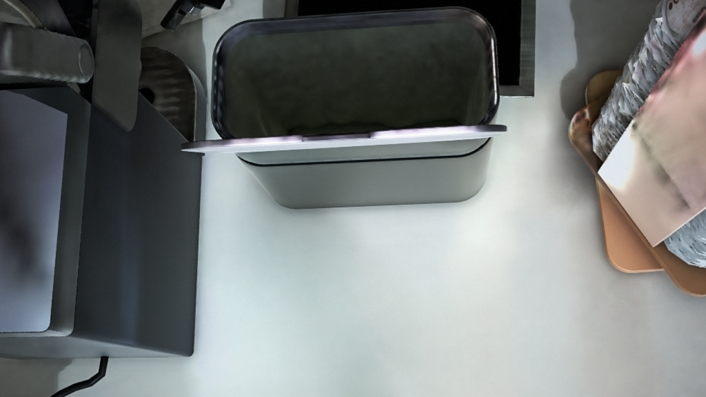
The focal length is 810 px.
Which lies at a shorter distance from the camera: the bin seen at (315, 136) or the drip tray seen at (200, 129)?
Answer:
the bin
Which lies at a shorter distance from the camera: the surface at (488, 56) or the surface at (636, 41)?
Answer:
the surface at (488, 56)
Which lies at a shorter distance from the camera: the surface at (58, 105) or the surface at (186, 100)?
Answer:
the surface at (58, 105)
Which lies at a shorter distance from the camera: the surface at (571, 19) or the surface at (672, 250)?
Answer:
the surface at (672, 250)
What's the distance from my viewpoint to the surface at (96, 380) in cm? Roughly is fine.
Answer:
82cm
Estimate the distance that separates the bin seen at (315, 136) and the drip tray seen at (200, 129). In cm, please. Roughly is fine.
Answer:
37cm
